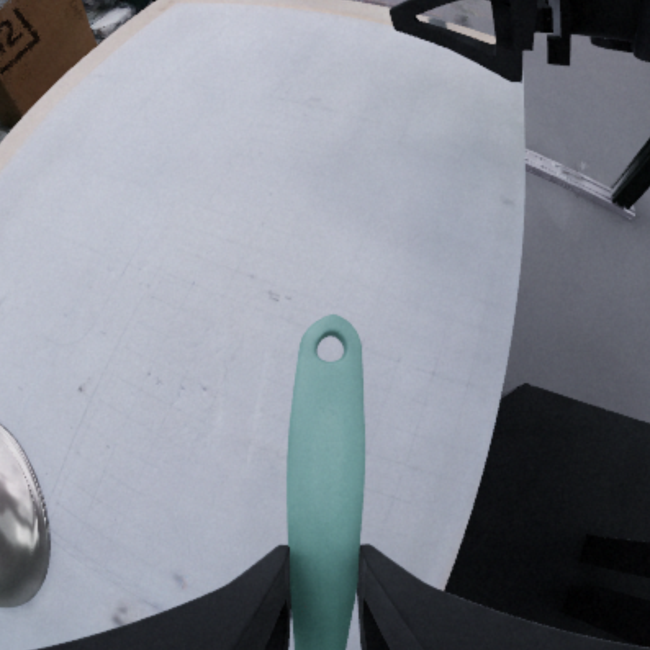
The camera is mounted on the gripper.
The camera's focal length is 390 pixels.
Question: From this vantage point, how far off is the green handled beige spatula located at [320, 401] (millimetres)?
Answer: Maybe 86mm.

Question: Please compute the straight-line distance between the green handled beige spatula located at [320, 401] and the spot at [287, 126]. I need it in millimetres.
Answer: Straight line: 294mm.

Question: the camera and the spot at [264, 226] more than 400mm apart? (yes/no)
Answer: No

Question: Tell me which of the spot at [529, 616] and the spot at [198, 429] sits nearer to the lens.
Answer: The nearer one is the spot at [198, 429].

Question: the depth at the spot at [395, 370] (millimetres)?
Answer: About 239mm from the camera.

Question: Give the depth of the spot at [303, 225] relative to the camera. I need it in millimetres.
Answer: 274mm.

